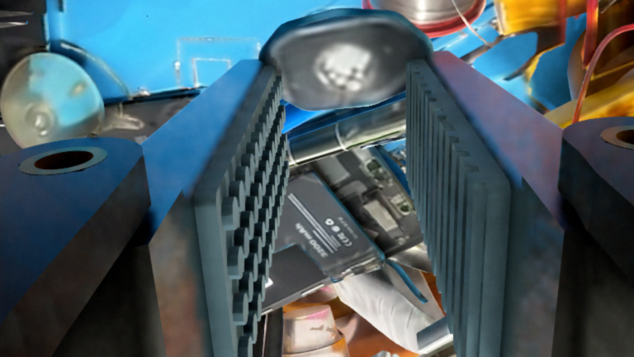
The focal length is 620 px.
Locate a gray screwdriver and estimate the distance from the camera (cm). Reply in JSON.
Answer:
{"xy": [300, 147], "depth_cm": 25.8}

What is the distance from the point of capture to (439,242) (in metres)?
0.076

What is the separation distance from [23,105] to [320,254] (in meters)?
0.140

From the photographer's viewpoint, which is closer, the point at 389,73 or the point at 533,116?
the point at 533,116

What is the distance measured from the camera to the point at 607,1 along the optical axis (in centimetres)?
21.2

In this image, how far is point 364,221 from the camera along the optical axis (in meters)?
0.284

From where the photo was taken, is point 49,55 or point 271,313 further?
point 271,313

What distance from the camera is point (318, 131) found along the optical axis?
0.842 ft

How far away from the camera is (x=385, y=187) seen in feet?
0.894

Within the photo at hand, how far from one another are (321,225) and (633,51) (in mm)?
141

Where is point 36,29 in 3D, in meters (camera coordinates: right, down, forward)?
(-0.100, -0.053, 0.222)

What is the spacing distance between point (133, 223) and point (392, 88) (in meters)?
0.077

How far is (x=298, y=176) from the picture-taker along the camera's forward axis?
26.5 centimetres

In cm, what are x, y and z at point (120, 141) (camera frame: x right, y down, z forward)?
(-1.5, -0.3, 4.8)

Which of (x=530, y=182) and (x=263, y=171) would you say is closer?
(x=530, y=182)

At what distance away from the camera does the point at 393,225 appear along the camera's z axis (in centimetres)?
27.6

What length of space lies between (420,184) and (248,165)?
0.034 metres

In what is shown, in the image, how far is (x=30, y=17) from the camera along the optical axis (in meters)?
0.218
